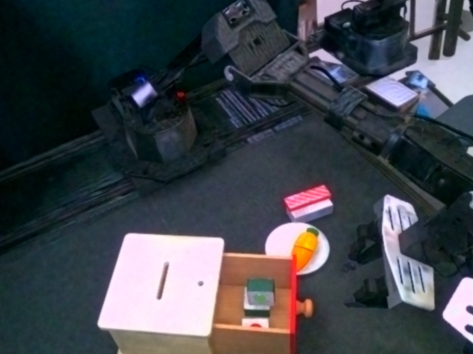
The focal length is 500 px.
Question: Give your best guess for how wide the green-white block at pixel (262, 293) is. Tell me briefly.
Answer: Just about 3.9 centimeters.

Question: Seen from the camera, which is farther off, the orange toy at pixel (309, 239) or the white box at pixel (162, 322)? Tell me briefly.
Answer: Looks like the orange toy.

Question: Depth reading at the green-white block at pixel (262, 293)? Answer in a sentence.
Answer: That's 68.8 centimeters.

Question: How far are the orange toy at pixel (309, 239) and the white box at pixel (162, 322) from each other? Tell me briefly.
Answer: Best guess: 27.6 centimeters.

